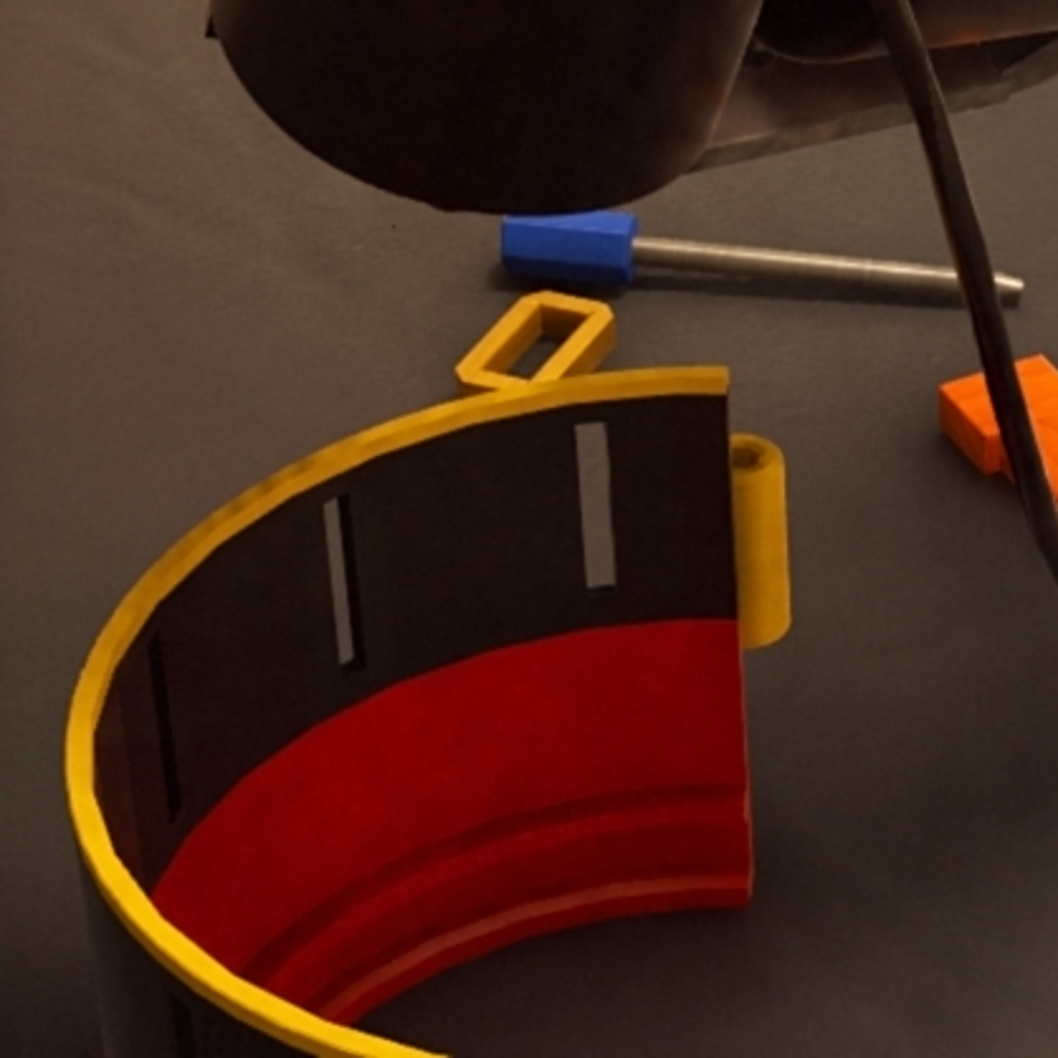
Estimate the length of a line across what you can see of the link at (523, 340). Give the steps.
Real size: about 2.4 cm
Edges: (471, 351), (614, 323)
Size in pixels = sqrt((614 - 471)^2 + (351 - 323)^2) = 146 px
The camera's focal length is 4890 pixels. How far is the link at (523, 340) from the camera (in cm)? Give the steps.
Depth = focal length * real size / size in pixels = 4890 * 2.4 / 146 = 80.4 cm
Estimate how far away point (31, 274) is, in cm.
83.2
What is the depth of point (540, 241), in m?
0.820
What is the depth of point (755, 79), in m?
0.594
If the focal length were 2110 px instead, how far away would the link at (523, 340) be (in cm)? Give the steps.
Depth = focal length * real size / size in pixels = 2110 * 2.4 / 146 = 34.7 cm
